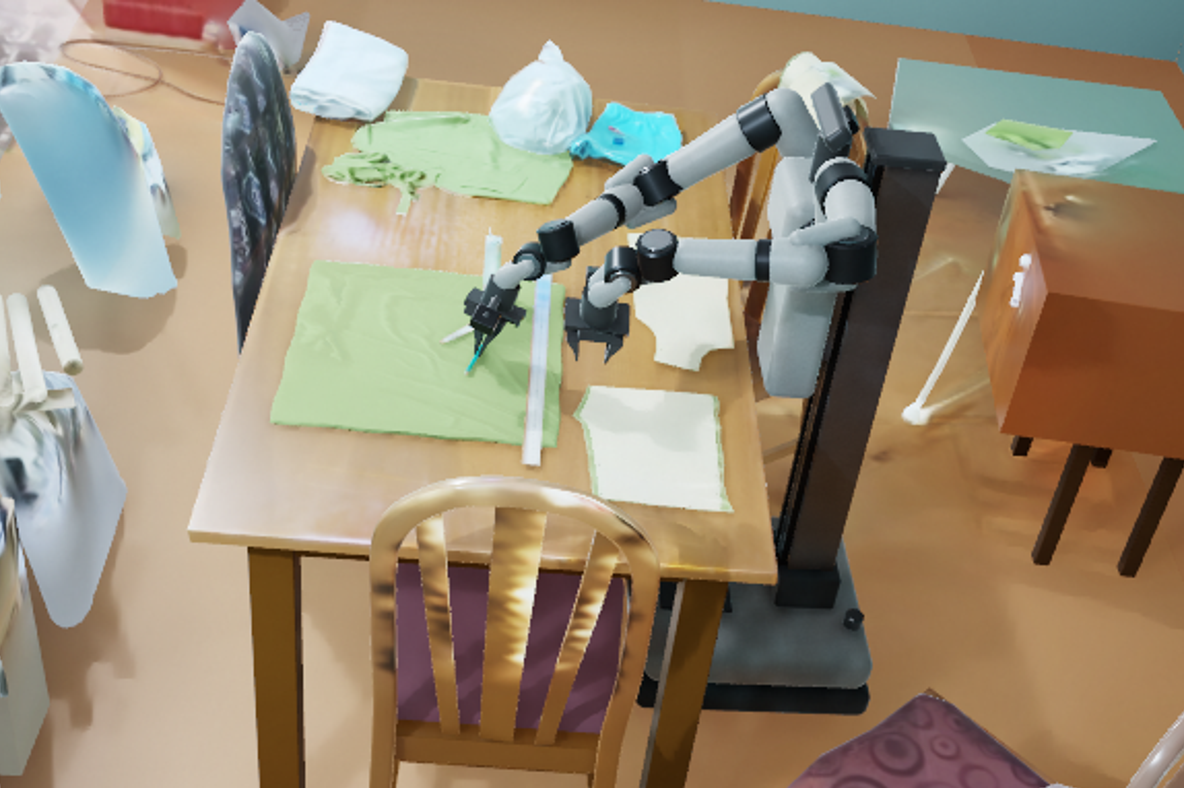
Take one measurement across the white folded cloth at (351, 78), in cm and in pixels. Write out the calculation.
Actual size ≈ 19.9 cm
Edges: (309, 62), (395, 95)
Apparent size = sqrt((395 - 309)^2 + (95 - 62)^2) = 92 px
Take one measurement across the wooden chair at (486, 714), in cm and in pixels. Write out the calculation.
Actual size ≈ 39.9 cm
Edges: (373, 709), (629, 721)
Apparent size = sqrt((629 - 373)^2 + (721 - 709)^2) = 256 px
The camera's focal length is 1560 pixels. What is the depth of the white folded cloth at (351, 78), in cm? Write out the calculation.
Distance from the camera = focal length * actual size / apparent size = 1560 * 19.9 / 92 = 337.4 cm
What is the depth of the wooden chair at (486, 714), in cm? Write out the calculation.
Distance from the camera = focal length * actual size / apparent size = 1560 * 39.9 / 256 = 243.1 cm
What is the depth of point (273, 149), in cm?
305.7
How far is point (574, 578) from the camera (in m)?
2.791
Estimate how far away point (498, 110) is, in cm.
337.2
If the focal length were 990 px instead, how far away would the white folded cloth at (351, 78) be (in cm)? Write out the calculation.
Distance from the camera = focal length * actual size / apparent size = 990 * 19.9 / 92 = 214.1 cm
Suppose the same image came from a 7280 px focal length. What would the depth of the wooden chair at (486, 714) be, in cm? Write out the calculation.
Distance from the camera = focal length * actual size / apparent size = 7280 * 39.9 / 256 = 1134.7 cm
